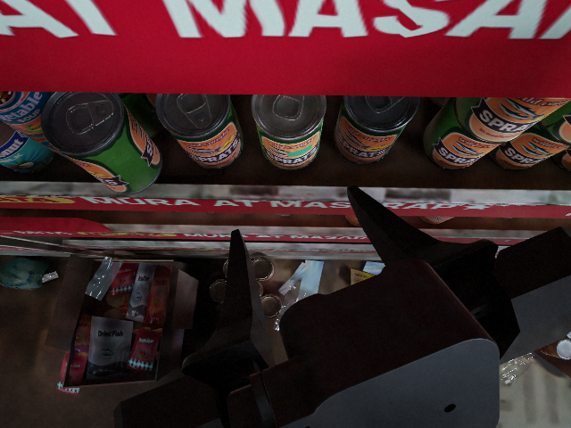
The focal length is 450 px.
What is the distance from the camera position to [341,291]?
0.12m

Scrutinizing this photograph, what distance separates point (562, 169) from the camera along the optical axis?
392 mm

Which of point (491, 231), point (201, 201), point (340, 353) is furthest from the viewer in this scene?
point (491, 231)

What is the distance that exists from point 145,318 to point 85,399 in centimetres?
37.7

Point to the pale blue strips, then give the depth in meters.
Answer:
(310,282), 1.289 meters

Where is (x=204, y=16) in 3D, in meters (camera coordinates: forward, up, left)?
(0.109, 0.048, 0.020)

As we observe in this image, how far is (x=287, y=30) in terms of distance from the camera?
0.11m

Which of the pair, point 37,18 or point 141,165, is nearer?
point 37,18

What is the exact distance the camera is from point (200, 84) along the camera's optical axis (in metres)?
0.15

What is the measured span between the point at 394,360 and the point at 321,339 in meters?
0.02

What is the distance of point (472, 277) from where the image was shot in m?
0.17

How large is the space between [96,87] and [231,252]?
0.10 meters

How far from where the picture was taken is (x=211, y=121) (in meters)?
0.32

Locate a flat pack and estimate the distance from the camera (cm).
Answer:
[118, 337], 109.2 cm

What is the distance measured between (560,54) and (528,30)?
0.02 meters

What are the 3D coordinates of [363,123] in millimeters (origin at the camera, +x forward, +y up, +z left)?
(314, 64, -55)

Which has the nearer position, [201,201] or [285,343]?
[285,343]

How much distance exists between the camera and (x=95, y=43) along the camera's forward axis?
0.403 ft

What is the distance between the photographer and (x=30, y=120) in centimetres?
29.5
